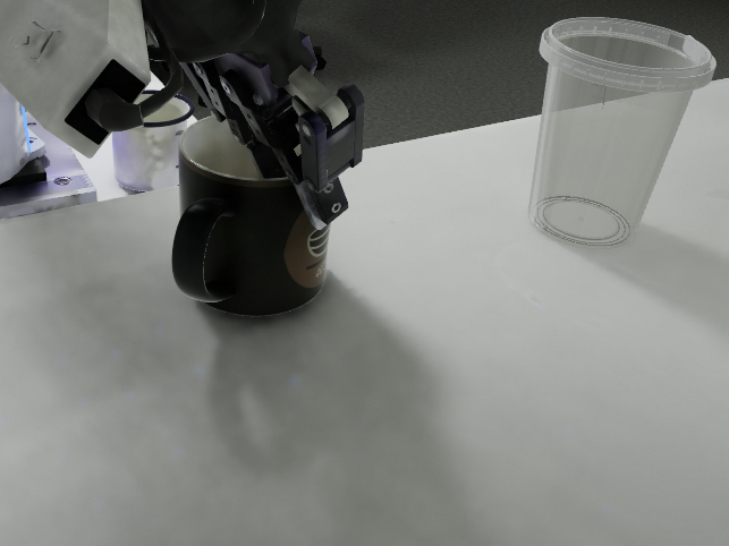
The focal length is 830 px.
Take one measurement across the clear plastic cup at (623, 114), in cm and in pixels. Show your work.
Real span ~ 15.4 cm
Edge pixels: (614, 248), (630, 20)
Span in pixels = sqrt((630 - 614)**2 + (248 - 20)**2) = 229 px
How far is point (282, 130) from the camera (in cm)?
38.1
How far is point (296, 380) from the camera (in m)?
0.43
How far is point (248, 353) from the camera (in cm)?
44.9
